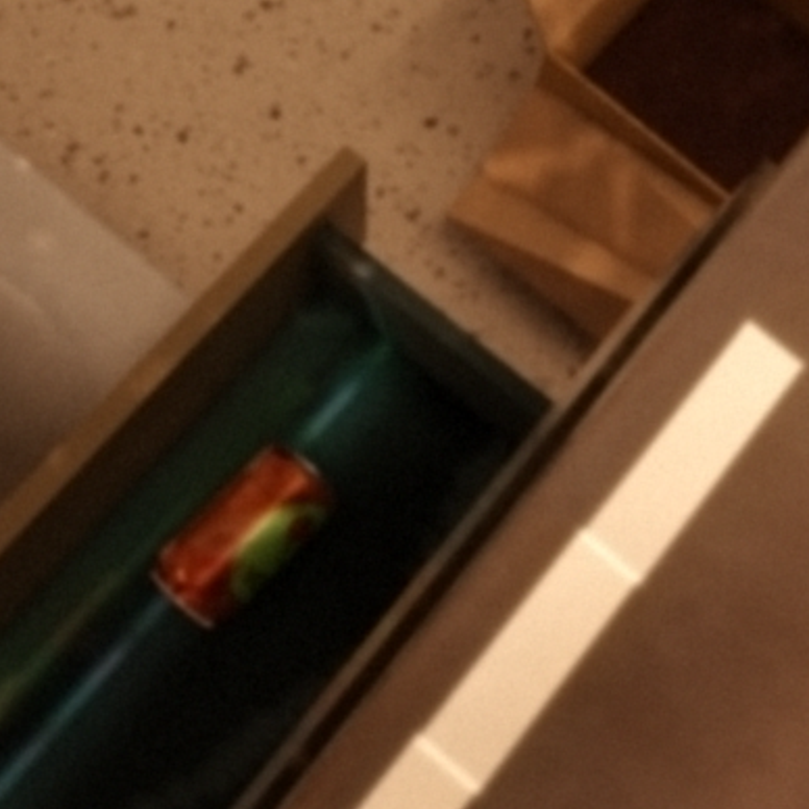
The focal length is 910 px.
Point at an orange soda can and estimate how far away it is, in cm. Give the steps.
Position in the image: (276, 518)
Opposite edges: (177, 603), (313, 467)
Apparent size = √((313 - 177)² + (603 - 467)²) = 192 px
True size ≈ 12.2 cm
Depth = focal length · true size / apparent size = 910 · 12.2 / 192 = 57.8 cm
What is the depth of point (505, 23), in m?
1.158
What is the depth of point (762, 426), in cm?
16.8
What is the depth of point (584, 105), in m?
0.911
